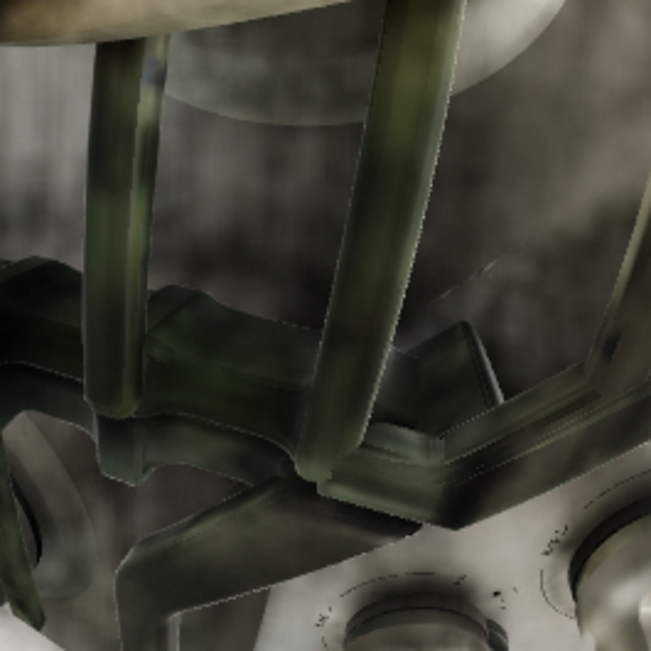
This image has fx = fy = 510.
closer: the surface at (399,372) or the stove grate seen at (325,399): The stove grate seen at (325,399).
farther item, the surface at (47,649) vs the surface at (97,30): The surface at (47,649).
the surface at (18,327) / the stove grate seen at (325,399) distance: 60 mm.
